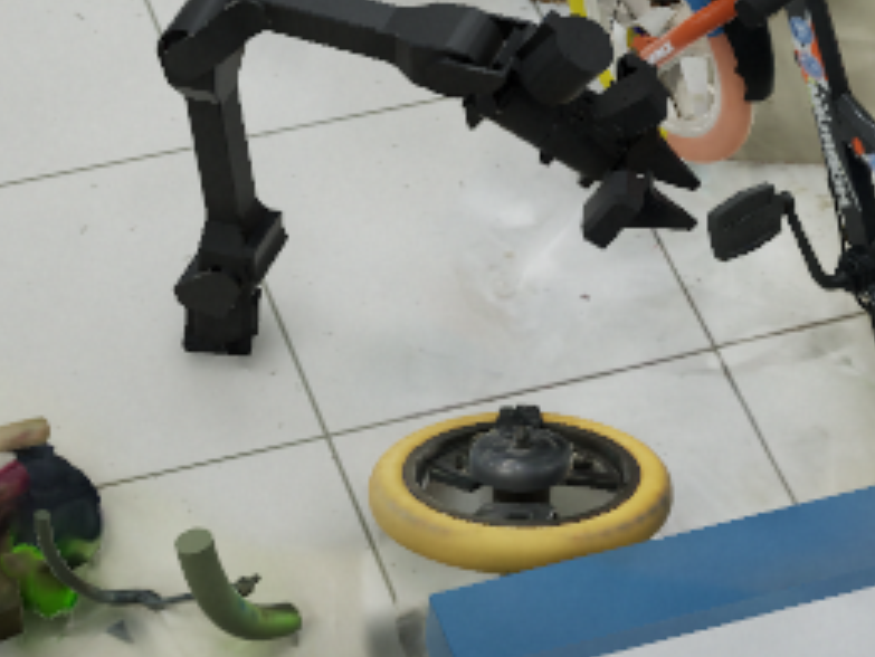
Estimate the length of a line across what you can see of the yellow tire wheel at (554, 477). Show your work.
Actual span ≈ 26.9 cm
Edges: (375, 522), (656, 453)
Span in pixels = √((656 - 375)² + (522 - 453)²) = 289 px
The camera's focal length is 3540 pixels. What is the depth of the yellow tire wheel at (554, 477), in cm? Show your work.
Depth = focal length · actual span / span in pixels = 3540 · 26.9 / 289 = 329.5 cm
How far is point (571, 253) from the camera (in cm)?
348.0
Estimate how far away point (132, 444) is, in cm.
324.3
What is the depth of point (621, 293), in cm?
344.7
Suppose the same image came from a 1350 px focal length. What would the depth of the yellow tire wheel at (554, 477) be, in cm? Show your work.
Depth = focal length · actual span / span in pixels = 1350 · 26.9 / 289 = 125.7 cm
